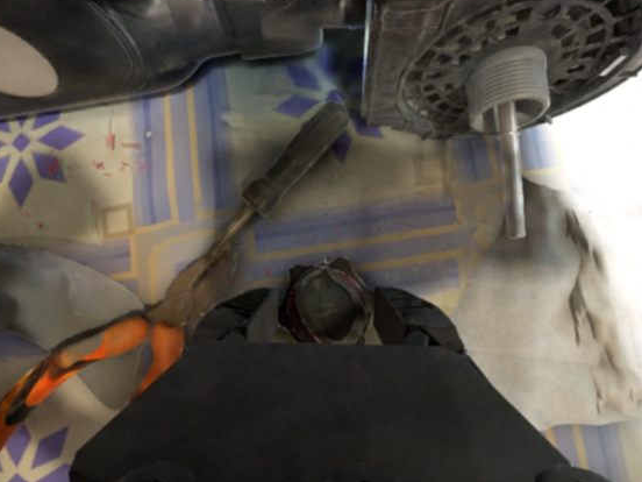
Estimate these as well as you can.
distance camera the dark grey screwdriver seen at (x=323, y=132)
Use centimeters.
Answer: 20.2 cm.
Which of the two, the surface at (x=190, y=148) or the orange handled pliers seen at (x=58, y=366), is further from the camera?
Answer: The surface at (x=190, y=148).
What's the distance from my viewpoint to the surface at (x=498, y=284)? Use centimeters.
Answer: 20.0 cm.
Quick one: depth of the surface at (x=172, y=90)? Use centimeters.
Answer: 23.0 cm.
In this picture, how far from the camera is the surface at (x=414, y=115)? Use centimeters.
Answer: 19.3 cm.
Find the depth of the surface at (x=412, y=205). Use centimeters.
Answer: 21.7 cm.
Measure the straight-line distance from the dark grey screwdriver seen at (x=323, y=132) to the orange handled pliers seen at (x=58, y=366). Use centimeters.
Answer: 21.6 cm.
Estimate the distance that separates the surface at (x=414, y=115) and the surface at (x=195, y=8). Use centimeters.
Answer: 14.1 cm.
